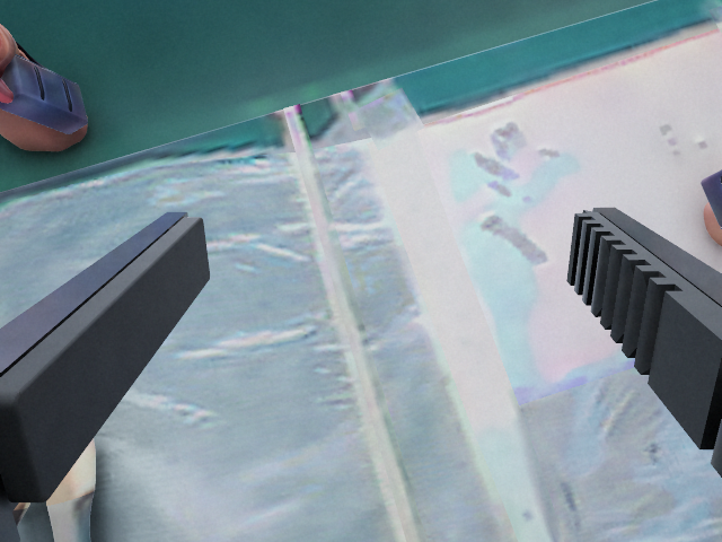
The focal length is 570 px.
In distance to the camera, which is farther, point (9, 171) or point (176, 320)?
point (9, 171)

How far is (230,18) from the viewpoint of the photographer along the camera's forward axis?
36.7cm

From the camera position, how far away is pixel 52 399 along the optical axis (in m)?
0.053

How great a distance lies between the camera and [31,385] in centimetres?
5.0

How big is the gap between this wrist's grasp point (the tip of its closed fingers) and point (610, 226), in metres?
0.035

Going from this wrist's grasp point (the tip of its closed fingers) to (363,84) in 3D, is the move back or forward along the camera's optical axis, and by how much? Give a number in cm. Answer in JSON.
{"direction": "forward", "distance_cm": 25.5}

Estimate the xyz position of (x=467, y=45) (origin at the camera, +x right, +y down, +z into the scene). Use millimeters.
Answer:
(66, -140, 357)

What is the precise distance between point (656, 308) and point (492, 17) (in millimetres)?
339

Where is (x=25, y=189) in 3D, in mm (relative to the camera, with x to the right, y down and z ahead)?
(-194, -47, 332)

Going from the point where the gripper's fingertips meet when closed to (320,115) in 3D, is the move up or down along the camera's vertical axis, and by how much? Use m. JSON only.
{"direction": "up", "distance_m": 0.086}

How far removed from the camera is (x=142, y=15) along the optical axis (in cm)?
36.9

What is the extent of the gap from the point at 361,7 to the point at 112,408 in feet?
1.158

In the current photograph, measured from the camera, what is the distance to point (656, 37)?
0.336m

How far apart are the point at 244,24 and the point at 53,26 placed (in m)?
0.124

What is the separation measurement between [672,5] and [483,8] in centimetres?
11.0

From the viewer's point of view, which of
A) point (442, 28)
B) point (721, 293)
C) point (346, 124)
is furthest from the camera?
point (442, 28)

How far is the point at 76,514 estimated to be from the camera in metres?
0.276

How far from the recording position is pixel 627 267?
7.4 centimetres

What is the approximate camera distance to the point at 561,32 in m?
0.339

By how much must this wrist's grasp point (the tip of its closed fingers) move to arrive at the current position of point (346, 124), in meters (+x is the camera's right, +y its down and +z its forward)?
(-0.013, -0.080, 0.234)

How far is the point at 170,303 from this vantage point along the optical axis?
0.082m

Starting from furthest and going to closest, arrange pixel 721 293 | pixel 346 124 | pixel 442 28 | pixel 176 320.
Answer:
pixel 442 28 > pixel 346 124 > pixel 176 320 > pixel 721 293

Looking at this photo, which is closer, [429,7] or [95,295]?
[95,295]

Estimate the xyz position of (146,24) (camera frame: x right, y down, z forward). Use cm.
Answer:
(-13.8, -15.8, 36.8)

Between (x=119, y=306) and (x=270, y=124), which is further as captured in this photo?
(x=270, y=124)

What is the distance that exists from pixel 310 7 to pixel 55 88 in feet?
0.525

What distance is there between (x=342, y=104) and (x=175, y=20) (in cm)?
12.9
